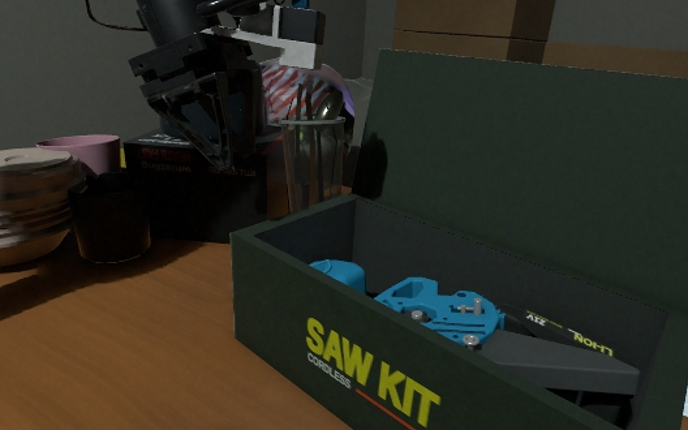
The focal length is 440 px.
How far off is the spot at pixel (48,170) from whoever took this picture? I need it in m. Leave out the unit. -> 0.518
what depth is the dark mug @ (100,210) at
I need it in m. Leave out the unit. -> 0.544
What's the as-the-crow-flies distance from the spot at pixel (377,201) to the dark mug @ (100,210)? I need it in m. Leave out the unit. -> 0.337
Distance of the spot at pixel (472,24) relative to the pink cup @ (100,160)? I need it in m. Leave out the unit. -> 1.727
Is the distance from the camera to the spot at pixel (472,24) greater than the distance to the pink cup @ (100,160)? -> Yes
